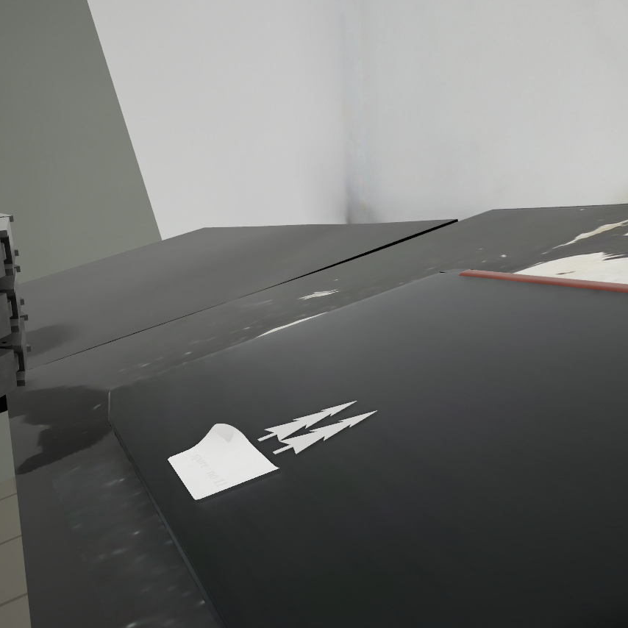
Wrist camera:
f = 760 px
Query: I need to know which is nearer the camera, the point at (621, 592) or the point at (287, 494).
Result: The point at (621, 592).
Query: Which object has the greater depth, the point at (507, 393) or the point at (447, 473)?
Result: The point at (507, 393).
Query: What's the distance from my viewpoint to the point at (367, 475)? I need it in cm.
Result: 26.3 cm.
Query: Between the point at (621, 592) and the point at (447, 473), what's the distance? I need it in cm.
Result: 8.2 cm.
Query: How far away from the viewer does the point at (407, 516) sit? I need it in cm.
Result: 22.9 cm.
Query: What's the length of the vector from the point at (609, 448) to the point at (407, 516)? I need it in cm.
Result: 6.7 cm.
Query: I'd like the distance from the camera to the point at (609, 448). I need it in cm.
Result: 23.7 cm.
